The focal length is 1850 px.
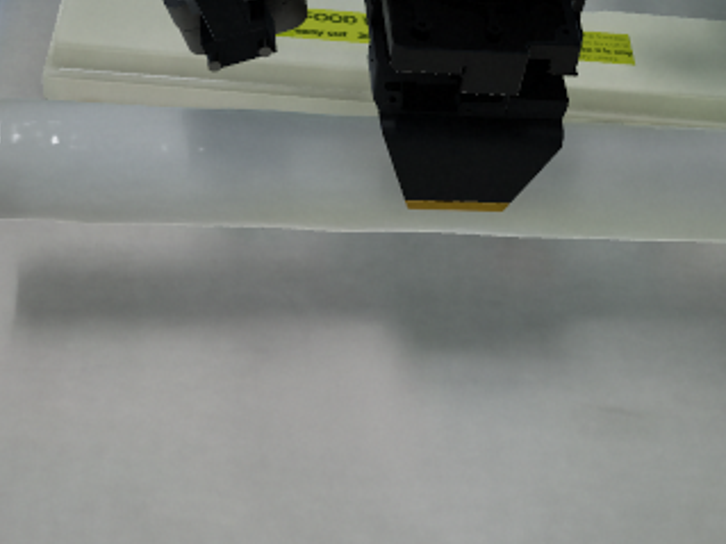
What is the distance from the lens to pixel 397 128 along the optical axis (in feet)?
1.922

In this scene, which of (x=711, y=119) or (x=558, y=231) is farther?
(x=711, y=119)

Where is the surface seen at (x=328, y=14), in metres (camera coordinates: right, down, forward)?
(-0.016, -0.118, 0.849)

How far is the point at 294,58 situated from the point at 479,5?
25.2 cm

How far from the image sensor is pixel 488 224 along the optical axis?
663 millimetres

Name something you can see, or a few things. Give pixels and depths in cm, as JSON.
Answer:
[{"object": "plastic wrap roll", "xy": [231, 165], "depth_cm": 63.8}]

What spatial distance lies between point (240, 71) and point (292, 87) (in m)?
0.024

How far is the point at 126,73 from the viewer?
81.3 centimetres

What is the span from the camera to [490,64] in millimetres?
561

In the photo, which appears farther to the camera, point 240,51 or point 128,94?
point 128,94

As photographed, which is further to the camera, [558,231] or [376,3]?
[558,231]

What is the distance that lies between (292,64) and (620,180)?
0.667 feet

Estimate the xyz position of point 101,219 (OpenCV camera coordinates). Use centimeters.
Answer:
(-9.1, -1.8, 64.4)

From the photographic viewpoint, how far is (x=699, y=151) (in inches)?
26.37

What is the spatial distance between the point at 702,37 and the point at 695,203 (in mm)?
218

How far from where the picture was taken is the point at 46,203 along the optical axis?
63.4 cm

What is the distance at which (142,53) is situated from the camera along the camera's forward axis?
80.8 centimetres

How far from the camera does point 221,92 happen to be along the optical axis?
81.1cm
